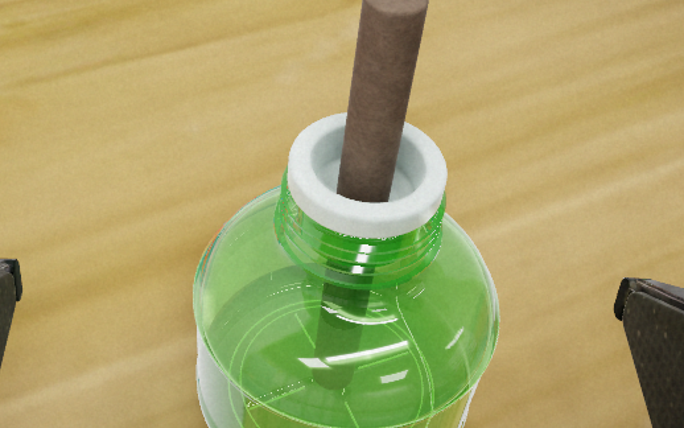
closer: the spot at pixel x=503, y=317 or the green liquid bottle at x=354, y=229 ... green liquid bottle at x=354, y=229
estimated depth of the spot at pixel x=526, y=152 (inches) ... 7.5
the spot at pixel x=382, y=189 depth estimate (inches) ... 4.1
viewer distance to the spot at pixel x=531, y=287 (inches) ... 6.4
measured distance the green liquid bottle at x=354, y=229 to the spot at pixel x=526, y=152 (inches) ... 3.9
